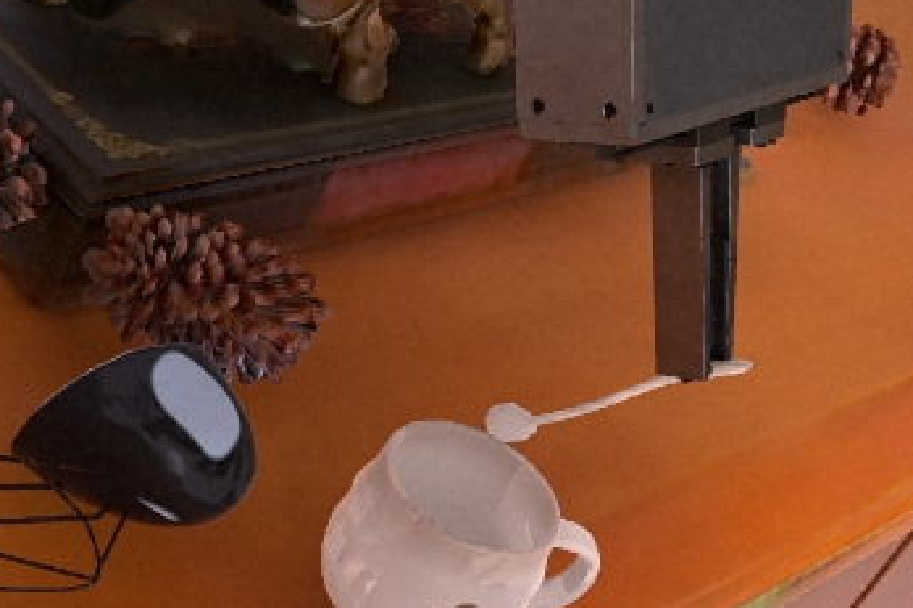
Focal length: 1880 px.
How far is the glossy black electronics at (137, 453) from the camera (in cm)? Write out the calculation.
True size ≈ 6.9 cm
Edge pixels: (94, 367), (175, 528)
Size in the image = √((175 - 94)² + (528 - 367)²) = 180 px
Depth = focal length × true size / size in the image = 1880 × 6.9 / 180 = 72.1 cm
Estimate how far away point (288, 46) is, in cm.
97.2
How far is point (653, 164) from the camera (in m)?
0.661
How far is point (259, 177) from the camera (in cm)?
88.8
